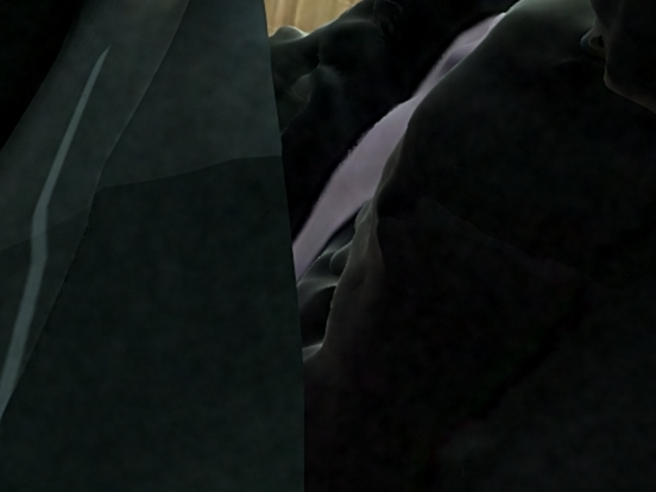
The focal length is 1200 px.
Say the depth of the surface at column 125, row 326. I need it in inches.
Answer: Around 6.9 inches.
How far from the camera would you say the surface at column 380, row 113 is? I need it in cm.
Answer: Depth: 53.4 centimeters.
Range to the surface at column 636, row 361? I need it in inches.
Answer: The surface at column 636, row 361 sits about 12.8 inches away.
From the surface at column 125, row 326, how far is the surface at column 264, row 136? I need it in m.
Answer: I get 0.035 meters.
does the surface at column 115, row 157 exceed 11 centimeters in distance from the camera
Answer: yes
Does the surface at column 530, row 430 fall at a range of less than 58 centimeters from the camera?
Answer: yes
